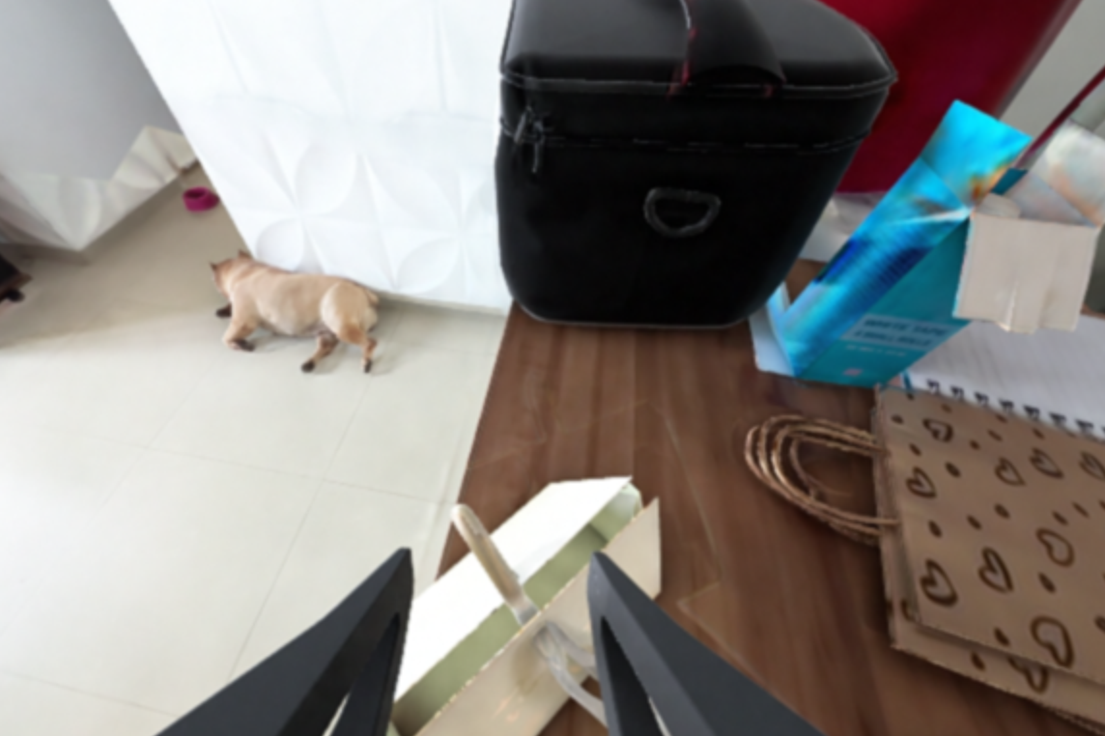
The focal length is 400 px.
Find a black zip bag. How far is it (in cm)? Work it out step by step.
Position in the image: (630, 114)
Edges: (494, 138), (856, 150)
Apparent size = √((856 − 494)² + (150 − 138)²) = 362 px
True size ≈ 18.9 cm
Distance = focal length × true size ÷ apparent size = 400 × 18.9 ÷ 362 = 20.9 cm
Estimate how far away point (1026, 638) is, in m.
0.169
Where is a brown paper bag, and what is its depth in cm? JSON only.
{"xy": [1076, 692], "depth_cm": 16.3}
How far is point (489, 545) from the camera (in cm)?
12.0
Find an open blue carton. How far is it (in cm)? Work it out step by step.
Position in the image: (939, 257)
Edges: (881, 202), (1037, 328)
Apparent size = √((1037 − 881)² + (328 − 202)²) = 201 px
True size ≈ 9.6 cm
Distance = focal length × true size ÷ apparent size = 400 × 9.6 ÷ 201 = 19.1 cm
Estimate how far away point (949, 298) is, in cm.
21.1
